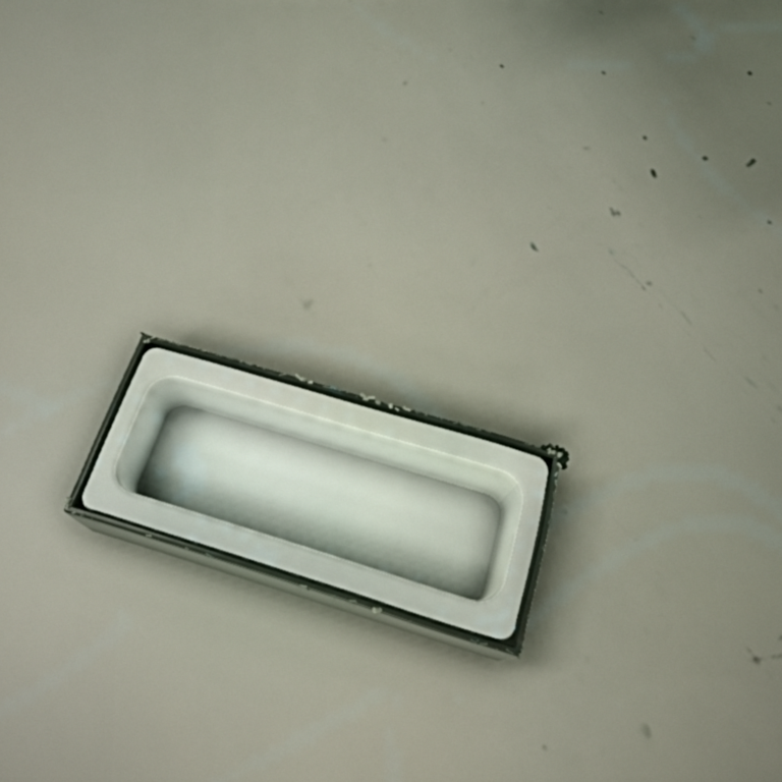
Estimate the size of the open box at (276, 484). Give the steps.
True size ≈ 10.6 cm
Edge pixels: (96, 435), (542, 557)
Apparent size = sqrt((542 - 96)^2 + (557 - 435)^2) = 462 px
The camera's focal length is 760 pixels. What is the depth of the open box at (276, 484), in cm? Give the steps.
Distance from the camera = focal length * true size / apparent size = 760 * 10.6 / 462 = 17.4 cm
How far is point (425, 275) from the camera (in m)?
0.220
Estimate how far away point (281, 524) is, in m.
0.188
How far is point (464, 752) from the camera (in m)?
0.174
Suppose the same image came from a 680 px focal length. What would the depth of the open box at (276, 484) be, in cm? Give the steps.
Distance from the camera = focal length * true size / apparent size = 680 * 10.6 / 462 = 15.6 cm
